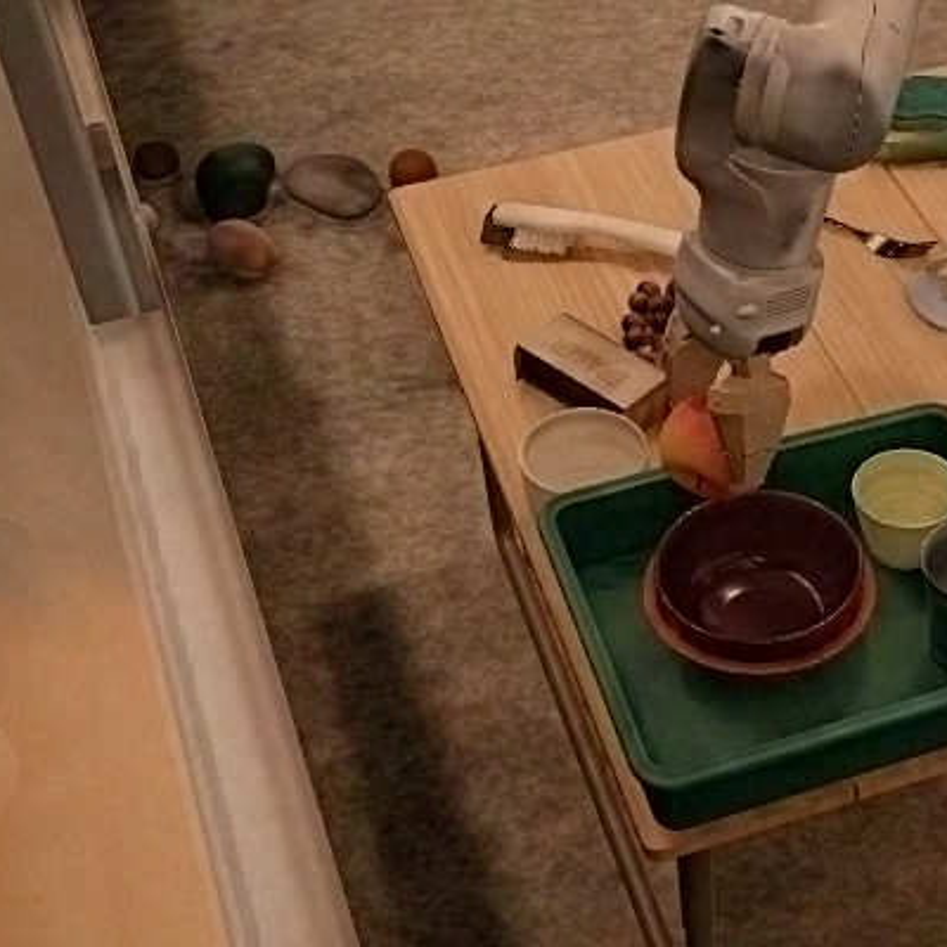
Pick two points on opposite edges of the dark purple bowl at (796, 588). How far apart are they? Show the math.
Real size ~ 14.6 cm
Edges: (653, 576), (864, 576)
Size in the image = 864 - 653 = 211 px
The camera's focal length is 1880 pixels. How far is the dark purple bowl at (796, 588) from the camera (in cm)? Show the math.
Distance from the camera = focal length * real size / size in the image = 1880 * 14.6 / 211 = 130.1 cm
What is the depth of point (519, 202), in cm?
175.2
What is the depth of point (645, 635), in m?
1.362
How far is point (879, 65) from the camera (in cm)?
108.4
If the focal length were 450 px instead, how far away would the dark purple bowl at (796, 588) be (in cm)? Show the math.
Distance from the camera = focal length * real size / size in the image = 450 * 14.6 / 211 = 31.1 cm
